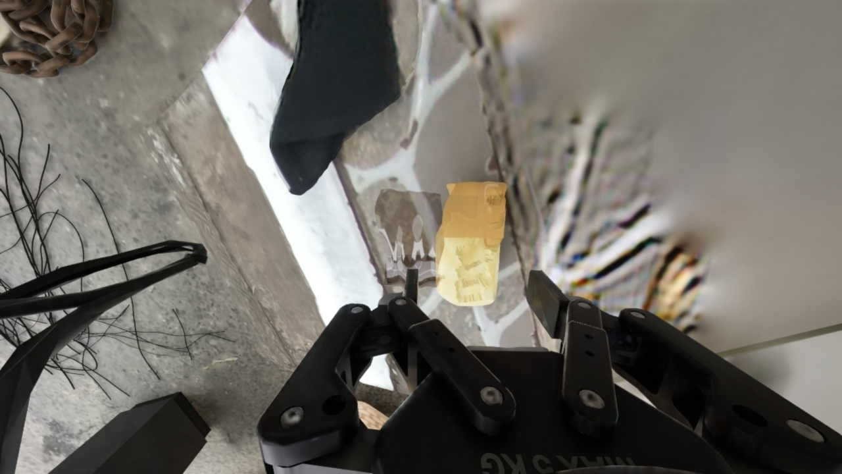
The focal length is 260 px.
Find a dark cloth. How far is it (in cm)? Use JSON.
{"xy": [346, 61], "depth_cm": 16.7}
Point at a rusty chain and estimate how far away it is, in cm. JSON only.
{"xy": [10, 26], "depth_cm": 29.3}
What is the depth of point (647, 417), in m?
0.069
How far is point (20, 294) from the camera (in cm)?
8.4
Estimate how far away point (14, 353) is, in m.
0.051
